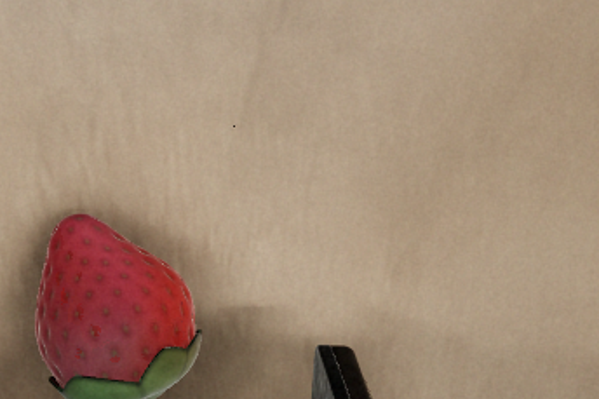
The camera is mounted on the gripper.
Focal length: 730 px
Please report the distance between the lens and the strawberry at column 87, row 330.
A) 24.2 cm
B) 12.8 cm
B
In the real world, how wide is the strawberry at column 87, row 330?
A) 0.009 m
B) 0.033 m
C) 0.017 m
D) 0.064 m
B
